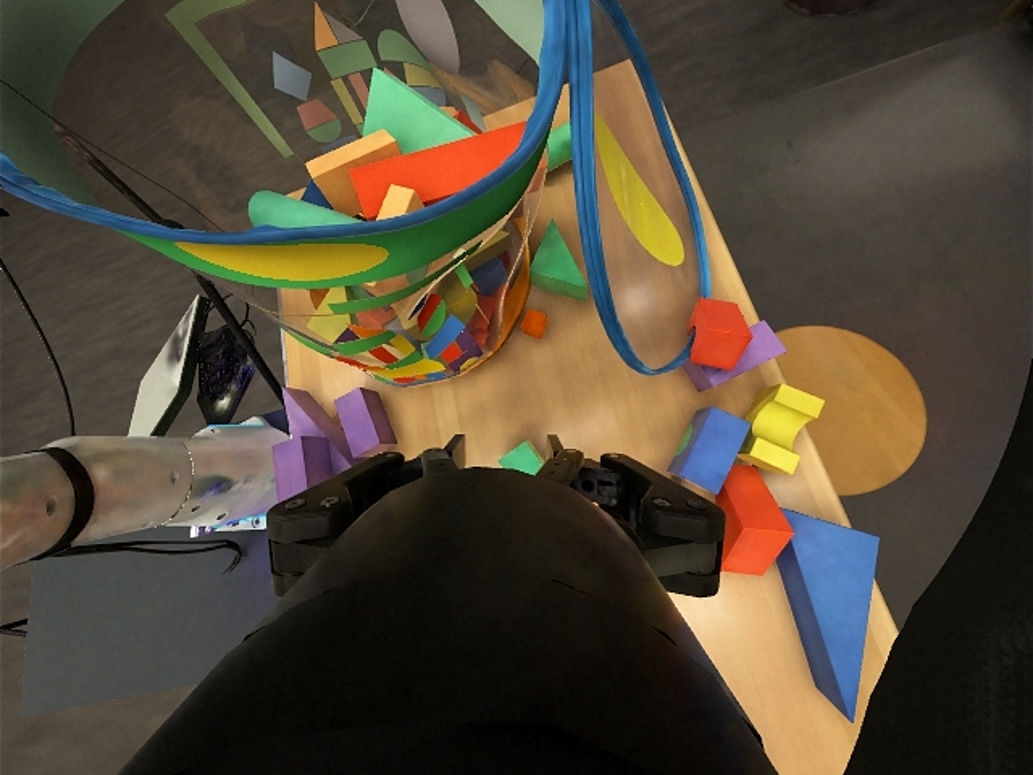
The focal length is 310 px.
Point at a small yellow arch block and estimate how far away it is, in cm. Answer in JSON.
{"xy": [791, 409], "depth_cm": 28.8}
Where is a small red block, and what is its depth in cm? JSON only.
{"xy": [715, 338], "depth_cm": 27.6}
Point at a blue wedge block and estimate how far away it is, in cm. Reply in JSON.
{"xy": [812, 562], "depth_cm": 26.4}
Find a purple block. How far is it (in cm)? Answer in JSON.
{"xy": [365, 428], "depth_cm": 35.8}
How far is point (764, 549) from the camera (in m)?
0.274
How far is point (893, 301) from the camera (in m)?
1.197
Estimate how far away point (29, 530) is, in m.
0.250
